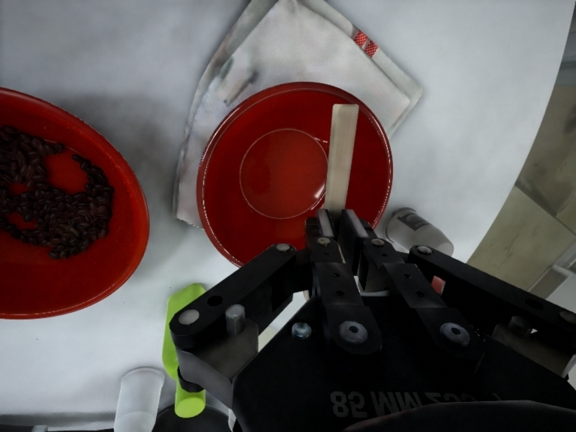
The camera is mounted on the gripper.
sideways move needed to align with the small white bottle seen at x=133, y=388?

Roughly 18.9 centimetres left for the small white bottle seen at x=133, y=388.

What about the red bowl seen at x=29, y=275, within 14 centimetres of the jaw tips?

No.

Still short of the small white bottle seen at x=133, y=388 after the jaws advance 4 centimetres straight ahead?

Yes.

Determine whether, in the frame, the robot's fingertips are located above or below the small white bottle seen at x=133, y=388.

In the frame, the robot's fingertips are above the small white bottle seen at x=133, y=388.

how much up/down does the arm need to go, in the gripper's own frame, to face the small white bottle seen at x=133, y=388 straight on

22.2 centimetres down.

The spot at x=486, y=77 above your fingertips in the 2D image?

Yes.

